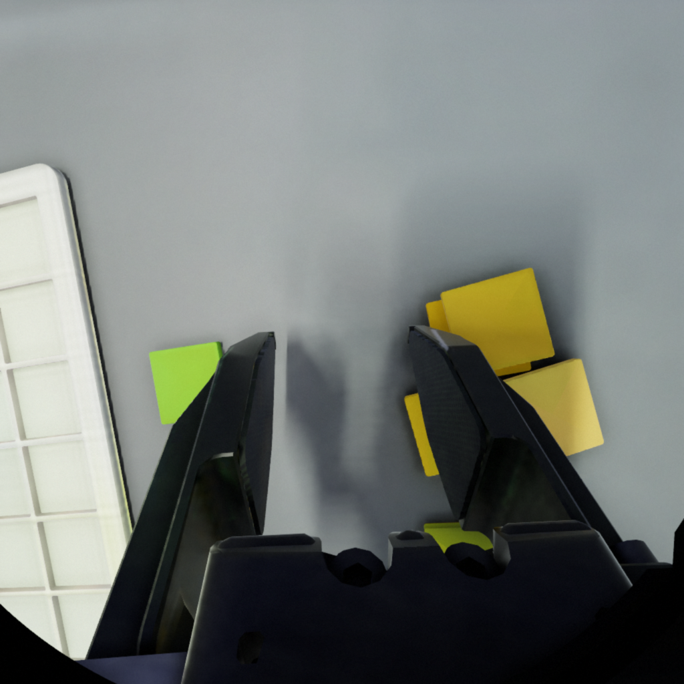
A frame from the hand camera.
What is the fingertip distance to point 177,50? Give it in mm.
115mm.
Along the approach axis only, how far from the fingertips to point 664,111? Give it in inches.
1.0in.
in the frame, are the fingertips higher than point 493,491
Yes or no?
Yes.
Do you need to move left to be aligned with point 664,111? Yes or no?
No.
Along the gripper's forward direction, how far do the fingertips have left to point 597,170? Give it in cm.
2.2cm.
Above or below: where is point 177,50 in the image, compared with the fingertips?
Above.
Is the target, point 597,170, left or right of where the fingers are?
Right.
